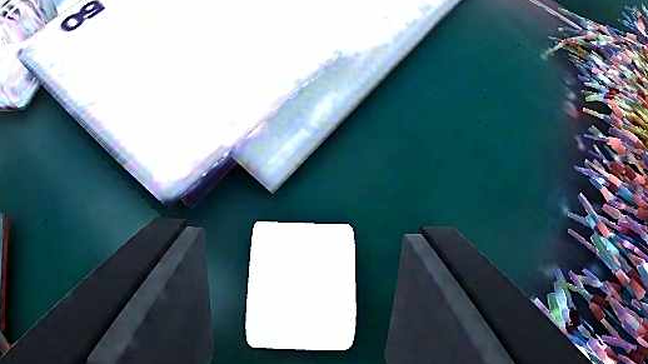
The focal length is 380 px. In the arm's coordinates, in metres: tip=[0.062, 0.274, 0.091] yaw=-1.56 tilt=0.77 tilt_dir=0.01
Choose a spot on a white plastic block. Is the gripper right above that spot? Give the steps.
White plastic block: pixel (309, 304)
Where the gripper would land: (300, 309)
Offset right in the image ≈ 0.002 m
Offset up in the image ≈ 0.001 m
Image right, in the arm's axes = (cos(yaw), sin(yaw)) = (cos(-1.56), sin(-1.56)) = (0.011, -1.000)
Image up, in the arm's axes = (-sin(yaw), cos(yaw)) = (1.000, 0.011)
Move = offset right · image right + offset up · image up = 0.002 · (0.011, -1.000) + 0.001 · (1.000, 0.011) = (0.001, -0.002) m
New position = tip + move = (0.062, 0.274) + (0.001, -0.002) = (0.063, 0.272) m
Distance to move = √(0.001² + (-0.002)²) = 0.002 m
Lined up (within 0.02 m)? 0.002 < 0.02, so yes
